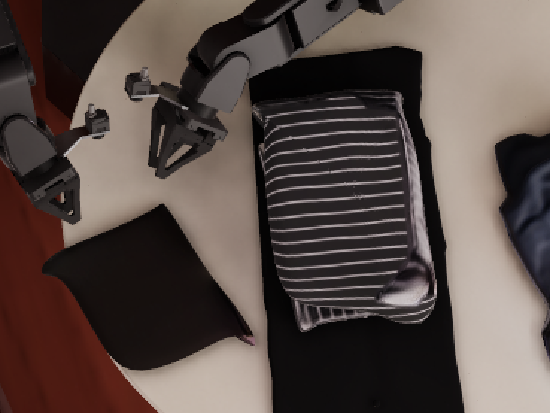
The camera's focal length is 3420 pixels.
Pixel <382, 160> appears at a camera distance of 14.4 ft.
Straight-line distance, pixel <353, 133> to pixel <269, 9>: 0.7 ft.
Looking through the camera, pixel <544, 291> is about 14.4 ft away.
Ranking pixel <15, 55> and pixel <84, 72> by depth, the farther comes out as pixel <84, 72>.
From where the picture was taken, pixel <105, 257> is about 14.4 ft away.
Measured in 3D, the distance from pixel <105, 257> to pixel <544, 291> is 1.9 ft.
